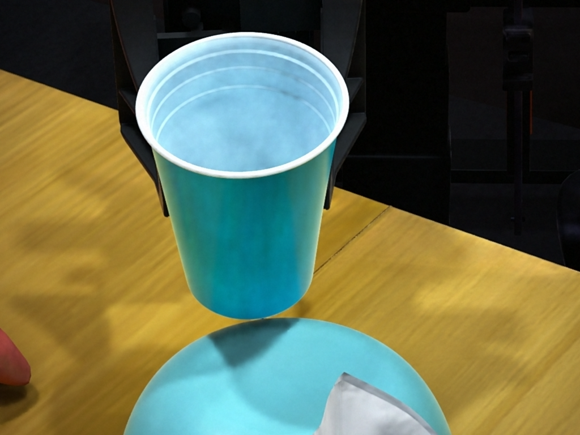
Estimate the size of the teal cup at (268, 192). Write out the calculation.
True size ≈ 13.3 cm
Opposite edges: (220, 34), (301, 297)
Size in the image = √((301 - 220)² + (297 - 34)²) = 275 px
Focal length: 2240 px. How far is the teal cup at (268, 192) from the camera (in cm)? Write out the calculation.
Distance = focal length · true size / size in the image = 2240 · 13.3 / 275 = 108.3 cm
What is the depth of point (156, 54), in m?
1.072
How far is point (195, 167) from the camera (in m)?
0.984
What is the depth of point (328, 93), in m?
1.033
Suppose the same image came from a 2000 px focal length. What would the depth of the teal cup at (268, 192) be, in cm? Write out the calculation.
Distance = focal length · true size / size in the image = 2000 · 13.3 / 275 = 96.7 cm
